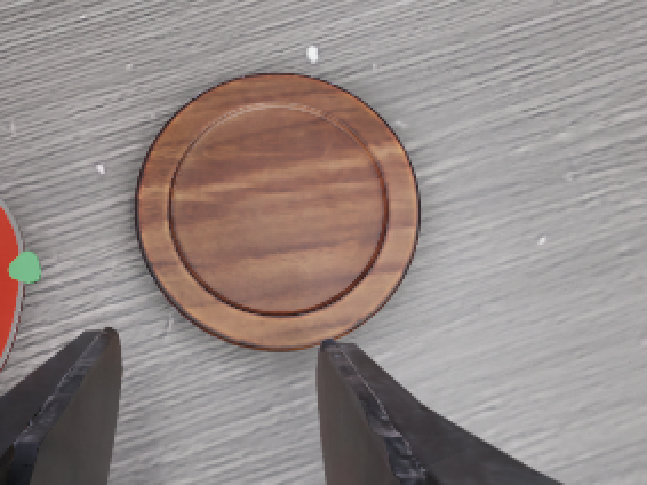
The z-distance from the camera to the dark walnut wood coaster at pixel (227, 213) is 25.3 centimetres.
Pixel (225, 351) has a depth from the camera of 25.0 centimetres.
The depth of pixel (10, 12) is 27.0 centimetres.
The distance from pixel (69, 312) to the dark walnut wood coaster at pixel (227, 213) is 5.9 centimetres.
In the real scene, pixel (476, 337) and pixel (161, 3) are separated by 15.2 centimetres, point to point.
